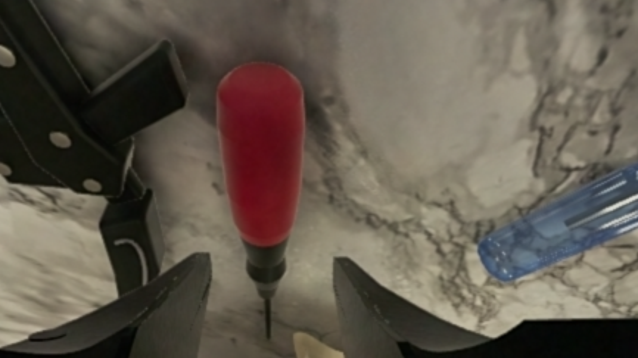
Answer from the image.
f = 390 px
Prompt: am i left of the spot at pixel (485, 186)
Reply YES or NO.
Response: YES

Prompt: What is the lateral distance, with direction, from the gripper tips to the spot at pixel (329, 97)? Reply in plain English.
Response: My estimate is 2.2cm right.

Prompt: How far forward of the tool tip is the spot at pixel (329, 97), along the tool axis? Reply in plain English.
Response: 2.3cm ahead.

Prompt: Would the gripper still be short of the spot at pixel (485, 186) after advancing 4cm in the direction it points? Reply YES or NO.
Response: NO

